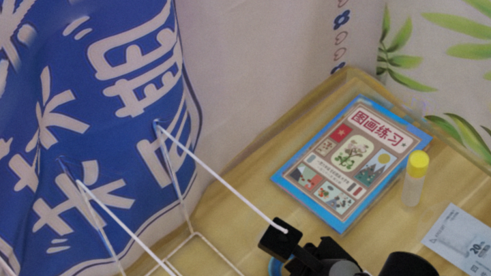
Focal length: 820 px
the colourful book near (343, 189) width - 13.8 cm
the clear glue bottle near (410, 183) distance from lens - 114.8 cm
